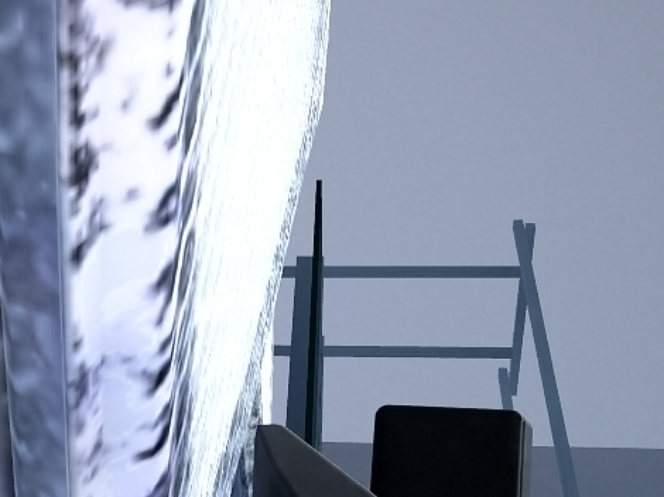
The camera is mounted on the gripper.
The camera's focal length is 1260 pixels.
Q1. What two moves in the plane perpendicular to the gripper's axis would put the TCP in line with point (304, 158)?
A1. right 4.6 cm, down 4.5 cm

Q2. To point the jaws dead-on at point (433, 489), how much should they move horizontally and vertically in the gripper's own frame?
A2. right 8.2 cm, down 12.8 cm

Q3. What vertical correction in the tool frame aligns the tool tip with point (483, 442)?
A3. down 11.5 cm

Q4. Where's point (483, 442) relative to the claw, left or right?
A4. right

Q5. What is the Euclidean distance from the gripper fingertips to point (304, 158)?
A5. 22.1 cm

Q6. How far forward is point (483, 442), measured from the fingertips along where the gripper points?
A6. 17.9 cm

